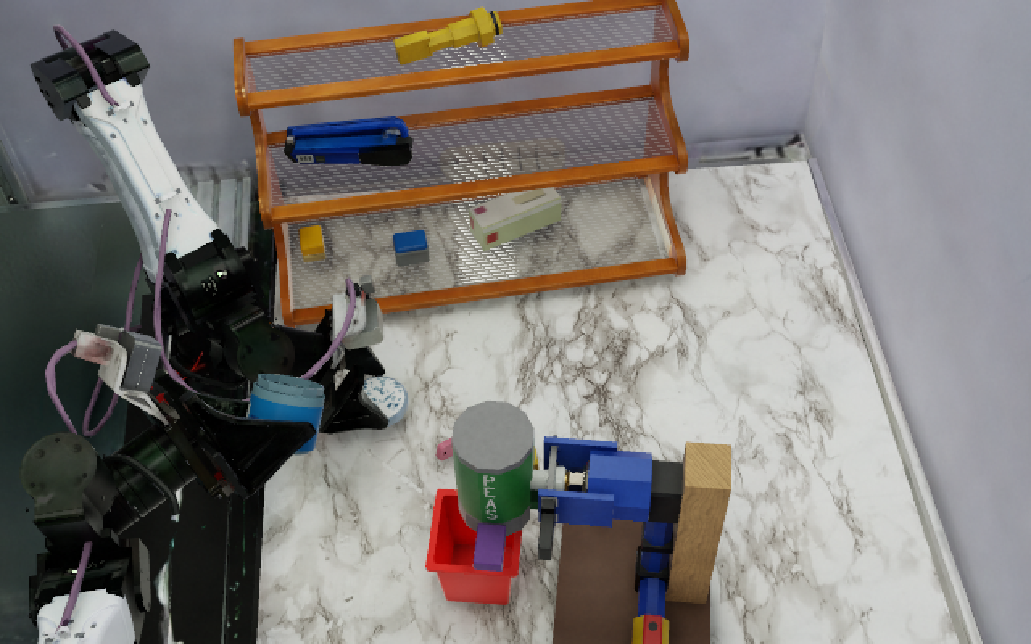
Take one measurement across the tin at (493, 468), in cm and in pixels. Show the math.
Actual size ≈ 6.9 cm
Edges: (454, 468), (533, 468)
Size in the image = 533 - 454 = 79 px
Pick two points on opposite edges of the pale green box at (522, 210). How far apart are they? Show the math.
Actual size ≈ 11.8 cm
Edges: (472, 231), (560, 196)
Size in the image = √((560 - 472)² + (231 - 196)²) = 95 px
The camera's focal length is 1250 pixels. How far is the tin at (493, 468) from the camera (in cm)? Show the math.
Distance from the camera = focal length · actual size / size in the image = 1250 · 6.9 / 79 = 109.2 cm
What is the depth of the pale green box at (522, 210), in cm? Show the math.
Distance from the camera = focal length · actual size / size in the image = 1250 · 11.8 / 95 = 155.3 cm
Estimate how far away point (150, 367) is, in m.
0.991
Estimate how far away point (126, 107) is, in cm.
121.1
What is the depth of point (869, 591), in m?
1.280
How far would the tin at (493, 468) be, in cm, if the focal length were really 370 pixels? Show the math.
Distance from the camera = focal length · actual size / size in the image = 370 · 6.9 / 79 = 32.3 cm
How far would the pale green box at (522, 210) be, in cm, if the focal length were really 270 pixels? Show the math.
Distance from the camera = focal length · actual size / size in the image = 270 · 11.8 / 95 = 33.5 cm
